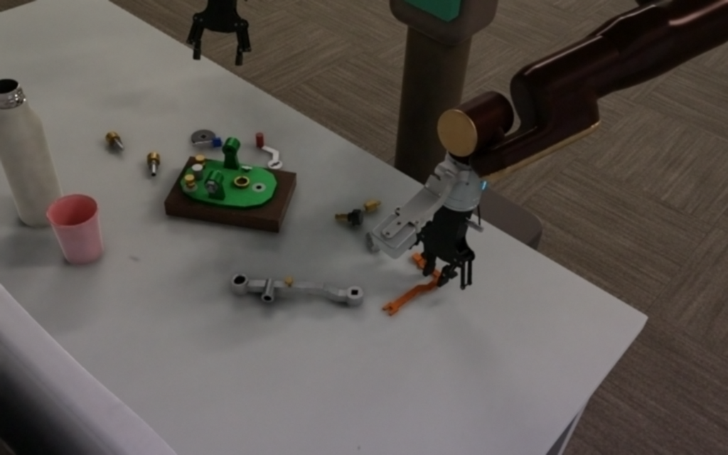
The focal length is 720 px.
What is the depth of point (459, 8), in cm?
128.0
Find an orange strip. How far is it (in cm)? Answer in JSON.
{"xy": [394, 307], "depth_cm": 100.6}
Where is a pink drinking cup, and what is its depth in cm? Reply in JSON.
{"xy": [77, 247], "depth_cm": 100.1}
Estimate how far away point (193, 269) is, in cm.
103.9
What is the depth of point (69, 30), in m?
1.503
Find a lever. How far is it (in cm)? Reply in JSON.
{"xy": [239, 280], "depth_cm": 101.6}
